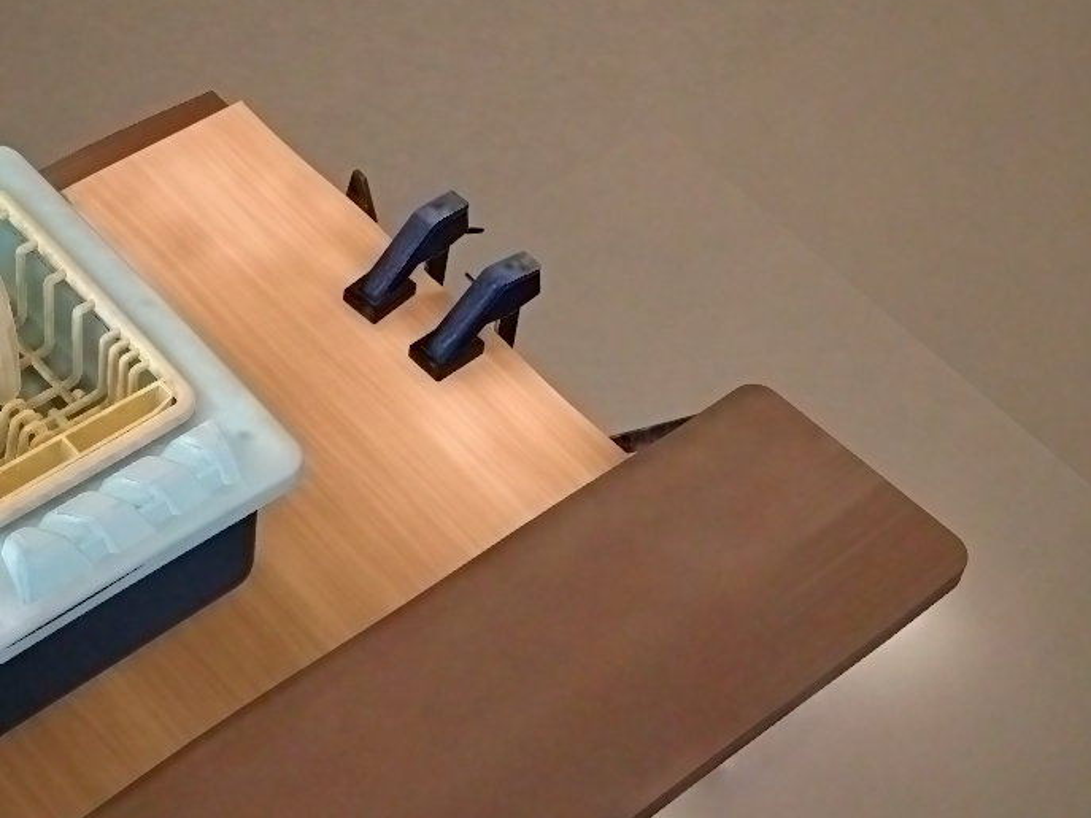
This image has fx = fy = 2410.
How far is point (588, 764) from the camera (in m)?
1.020
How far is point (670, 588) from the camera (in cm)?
108.6
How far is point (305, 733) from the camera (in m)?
1.013
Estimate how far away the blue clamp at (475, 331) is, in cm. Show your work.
Physical size: about 8.3 cm
Edge pixels: (431, 376), (540, 265)
Size in pixels = sqrt((540 - 431)^2 + (376 - 265)^2) = 156 px
Depth = focal length * physical size / size in pixels = 2410 * 8.3 / 156 = 128.2 cm
